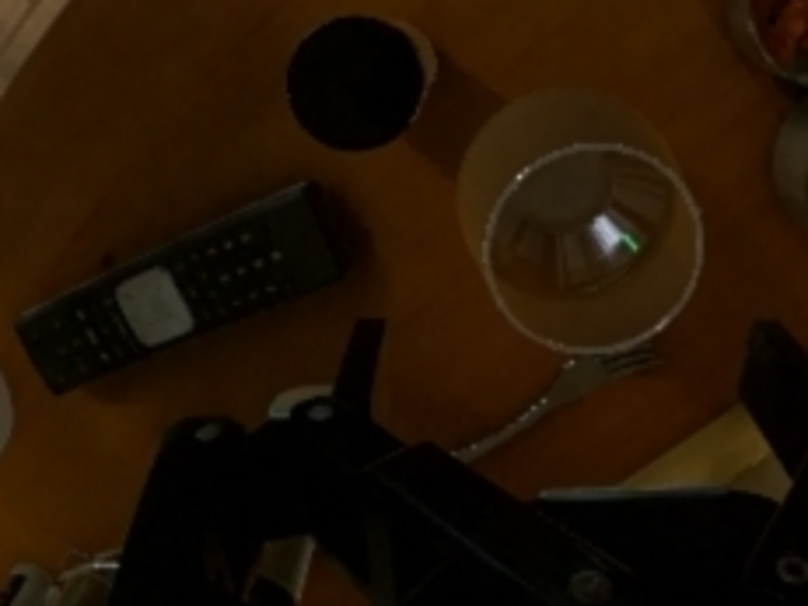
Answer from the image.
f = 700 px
The distance from the glass cup near (582, 243) to the black remote near (229, 285) is 16.3 cm.
The estimated depth of the silver utensil from the camera is 35.6 cm.
To fit around the glass cup near (582, 243), the fingers should spread 6.9 cm.
Lengthwise, the glass cup near (582, 243) comes in at around 9.9 cm.
Looking through the camera, the black remote is about 30.6 cm away.
